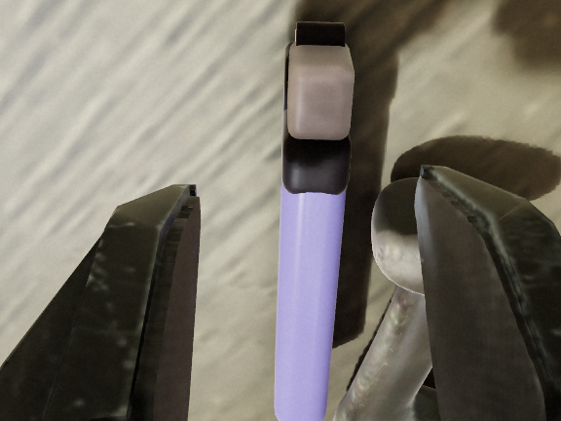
depth to the purple lighter at <302, 269> (centimetres)	13
the purple lighter at <302, 269> distance from point <201, 390> (centimetres)	6
distance from camera to point <241, 292> (centimetres)	16
range delta point <201, 390> minus point <22, 79> (centimetres)	4
